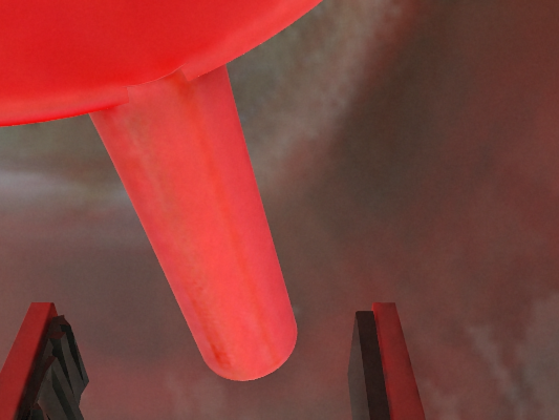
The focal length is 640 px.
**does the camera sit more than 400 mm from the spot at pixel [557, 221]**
no

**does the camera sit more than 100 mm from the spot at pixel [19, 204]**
yes

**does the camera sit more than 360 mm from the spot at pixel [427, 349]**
no

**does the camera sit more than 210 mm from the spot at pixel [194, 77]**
no

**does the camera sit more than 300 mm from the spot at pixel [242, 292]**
no

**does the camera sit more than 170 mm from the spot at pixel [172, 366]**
yes

